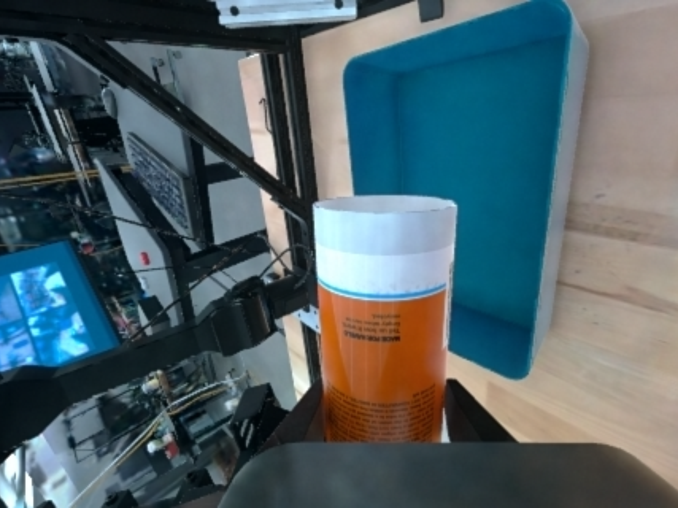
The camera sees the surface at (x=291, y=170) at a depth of 512 mm.
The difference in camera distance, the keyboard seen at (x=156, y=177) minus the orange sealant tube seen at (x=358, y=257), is 800 mm.
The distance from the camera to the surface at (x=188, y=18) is 335 mm.
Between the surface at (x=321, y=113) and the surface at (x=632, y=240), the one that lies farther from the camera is the surface at (x=321, y=113).
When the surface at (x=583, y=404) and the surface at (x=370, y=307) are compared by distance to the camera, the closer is the surface at (x=370, y=307).
